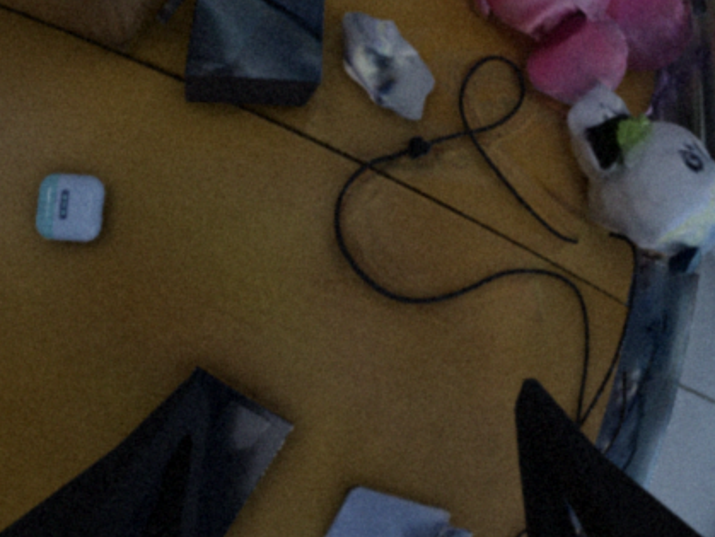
[request] Does the gap between the lens and the black box @ x=236, y=31 exceed 40 centimeters?
[reply] No.
[request] Which one is less deep in the scene, the point at x=125, y=365 or the pink plush toy @ x=603, y=24?
[reply] point at x=125, y=365
[request] Which lies at the greater depth: the point at x=215, y=445 or the white plush panda @ x=649, y=166?
[reply] white plush panda @ x=649, y=166
